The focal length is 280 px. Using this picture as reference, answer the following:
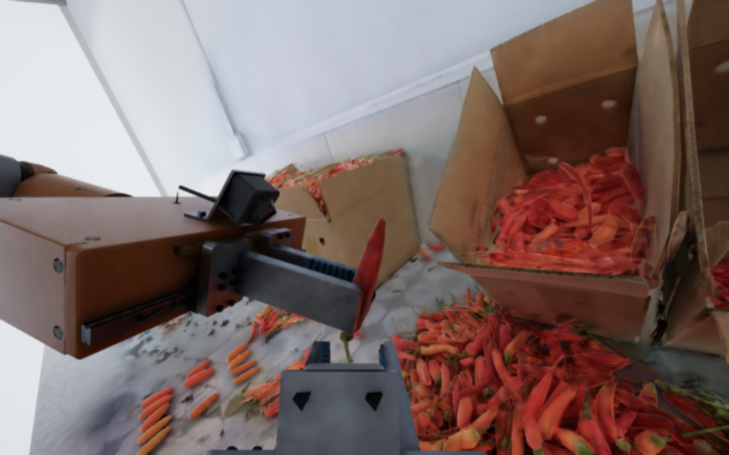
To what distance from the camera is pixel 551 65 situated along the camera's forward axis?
34.5cm

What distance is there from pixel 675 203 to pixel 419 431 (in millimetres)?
263

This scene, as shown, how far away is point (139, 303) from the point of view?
121 millimetres

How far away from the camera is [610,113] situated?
14.36 inches

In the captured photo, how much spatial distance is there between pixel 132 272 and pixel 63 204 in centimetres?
7.2

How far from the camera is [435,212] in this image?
0.28 m

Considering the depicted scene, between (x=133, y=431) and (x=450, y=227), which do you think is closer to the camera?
(x=450, y=227)

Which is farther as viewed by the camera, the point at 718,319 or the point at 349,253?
the point at 349,253

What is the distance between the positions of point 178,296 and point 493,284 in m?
0.30

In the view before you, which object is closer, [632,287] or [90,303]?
[90,303]

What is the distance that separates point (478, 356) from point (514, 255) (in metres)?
0.14

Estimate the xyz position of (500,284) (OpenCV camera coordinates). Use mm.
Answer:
(151, 64, 311)

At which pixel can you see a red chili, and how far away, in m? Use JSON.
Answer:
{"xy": [542, 245], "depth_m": 0.306}

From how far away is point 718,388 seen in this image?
10.37 inches

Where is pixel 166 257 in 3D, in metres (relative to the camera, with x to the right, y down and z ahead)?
(-0.090, 0.013, 0.128)

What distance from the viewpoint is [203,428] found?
40.0 cm

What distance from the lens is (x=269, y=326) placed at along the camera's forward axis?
0.56 m

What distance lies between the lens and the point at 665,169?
0.640ft
